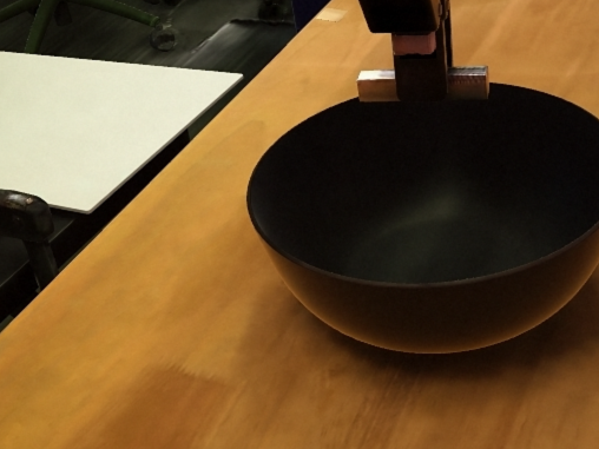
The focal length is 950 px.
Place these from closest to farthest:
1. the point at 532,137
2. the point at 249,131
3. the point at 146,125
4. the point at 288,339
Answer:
the point at 288,339 → the point at 532,137 → the point at 249,131 → the point at 146,125

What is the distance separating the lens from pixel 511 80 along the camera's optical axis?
0.63 meters

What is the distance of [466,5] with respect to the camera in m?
0.74

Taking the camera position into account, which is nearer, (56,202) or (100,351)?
(100,351)

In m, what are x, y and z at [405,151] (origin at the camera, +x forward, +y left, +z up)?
(0.516, -0.057, 0.040)

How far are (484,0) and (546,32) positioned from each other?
8.0cm

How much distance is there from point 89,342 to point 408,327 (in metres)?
0.17

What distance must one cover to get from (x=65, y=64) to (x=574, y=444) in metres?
0.60

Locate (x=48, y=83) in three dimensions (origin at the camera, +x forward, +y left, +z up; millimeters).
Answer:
(809, 213, 120)

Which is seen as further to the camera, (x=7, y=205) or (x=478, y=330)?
(x=7, y=205)

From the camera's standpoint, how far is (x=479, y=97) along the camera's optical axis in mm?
412

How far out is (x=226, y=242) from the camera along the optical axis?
0.53 m

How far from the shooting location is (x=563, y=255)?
0.37 meters

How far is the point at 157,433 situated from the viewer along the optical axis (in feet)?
1.37

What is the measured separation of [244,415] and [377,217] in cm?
14.4

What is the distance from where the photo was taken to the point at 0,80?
0.83 meters

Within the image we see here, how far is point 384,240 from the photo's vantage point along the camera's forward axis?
0.50 m
